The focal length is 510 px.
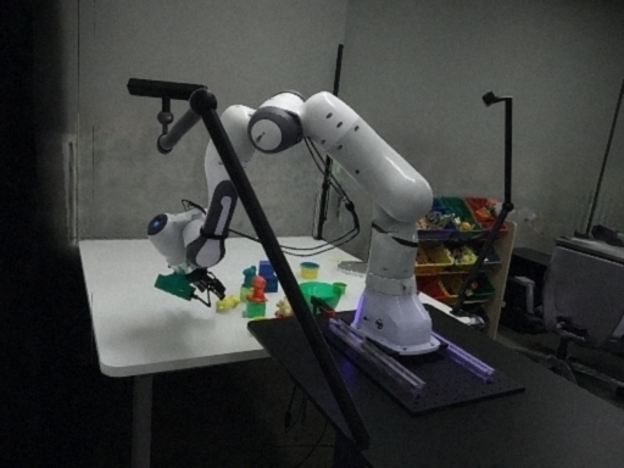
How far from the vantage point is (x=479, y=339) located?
1.34 metres

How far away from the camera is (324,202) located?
267.3 centimetres

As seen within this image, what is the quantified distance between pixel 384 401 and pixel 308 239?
176.7cm

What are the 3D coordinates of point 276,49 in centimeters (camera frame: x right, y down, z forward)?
(-17.4, -89.5, 245.5)

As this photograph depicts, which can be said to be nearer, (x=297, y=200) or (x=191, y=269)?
(x=191, y=269)

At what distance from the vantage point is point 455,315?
178.9 centimetres

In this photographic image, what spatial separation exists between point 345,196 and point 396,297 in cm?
26.1

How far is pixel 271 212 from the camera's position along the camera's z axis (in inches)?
104.40

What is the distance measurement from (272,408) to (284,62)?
1.63 meters

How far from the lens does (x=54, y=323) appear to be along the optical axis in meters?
2.30

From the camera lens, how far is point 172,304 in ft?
5.40

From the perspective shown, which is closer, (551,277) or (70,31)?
(70,31)

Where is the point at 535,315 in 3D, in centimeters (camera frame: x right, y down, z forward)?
(117.1, 42.4, 265.3)

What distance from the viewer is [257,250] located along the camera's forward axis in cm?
240.0

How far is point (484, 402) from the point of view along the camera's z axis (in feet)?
3.36

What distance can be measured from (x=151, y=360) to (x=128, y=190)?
123.6 cm

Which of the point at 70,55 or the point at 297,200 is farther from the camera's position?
the point at 297,200
